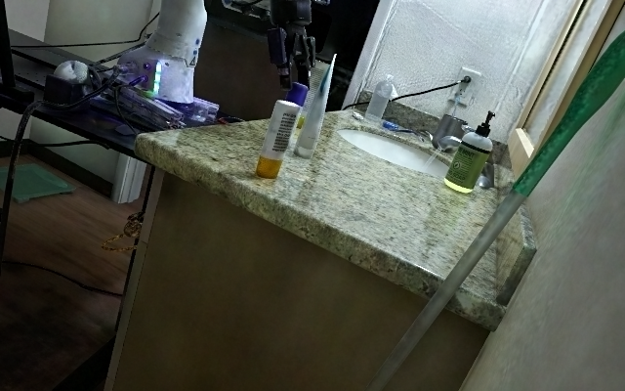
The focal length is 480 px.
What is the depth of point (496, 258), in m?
0.718
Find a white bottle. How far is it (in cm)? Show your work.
Location: (289, 110)
Edge pixels: (270, 159), (289, 101)
Apparent size = √((289 − 270)² + (159 − 101)²) = 61 px
Physical size ≈ 8.7 cm
Distance from the camera = focal length × physical size ÷ apparent size = 480 × 8.7 ÷ 61 = 68.5 cm
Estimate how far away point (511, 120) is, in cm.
161.9
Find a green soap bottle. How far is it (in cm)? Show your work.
Location: (457, 173)
Edge pixels: (455, 189), (480, 135)
Apparent size = √((480 − 455)² + (189 − 135)²) = 60 px
Physical size ≈ 12.7 cm
Distance from the camera = focal length × physical size ÷ apparent size = 480 × 12.7 ÷ 60 = 101.6 cm
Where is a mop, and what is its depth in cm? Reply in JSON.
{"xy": [611, 65], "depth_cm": 45.5}
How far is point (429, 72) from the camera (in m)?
1.685
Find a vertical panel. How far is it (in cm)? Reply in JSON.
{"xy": [158, 180], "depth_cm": 74.2}
